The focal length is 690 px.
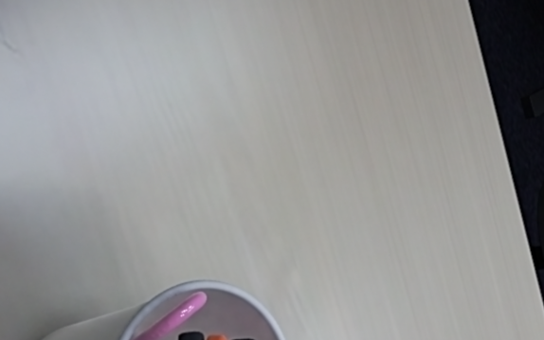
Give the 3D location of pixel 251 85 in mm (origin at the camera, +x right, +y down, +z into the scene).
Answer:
(-10, -43, 369)

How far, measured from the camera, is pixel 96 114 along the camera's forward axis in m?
0.306

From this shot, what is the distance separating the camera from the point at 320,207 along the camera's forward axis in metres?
0.387

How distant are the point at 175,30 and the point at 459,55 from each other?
25.7cm

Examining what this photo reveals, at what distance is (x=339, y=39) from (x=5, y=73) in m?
0.206

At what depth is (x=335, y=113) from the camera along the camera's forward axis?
410 millimetres

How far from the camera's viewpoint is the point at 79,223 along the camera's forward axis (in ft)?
0.952

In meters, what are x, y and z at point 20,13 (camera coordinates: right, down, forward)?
(-0.097, -0.060, 0.292)

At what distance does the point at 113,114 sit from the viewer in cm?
31.1

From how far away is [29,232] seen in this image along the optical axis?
0.905ft

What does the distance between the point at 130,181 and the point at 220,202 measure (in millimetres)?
49

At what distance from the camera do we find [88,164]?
0.298 m

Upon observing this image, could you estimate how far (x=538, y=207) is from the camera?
1217 millimetres

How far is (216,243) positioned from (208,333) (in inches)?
3.22
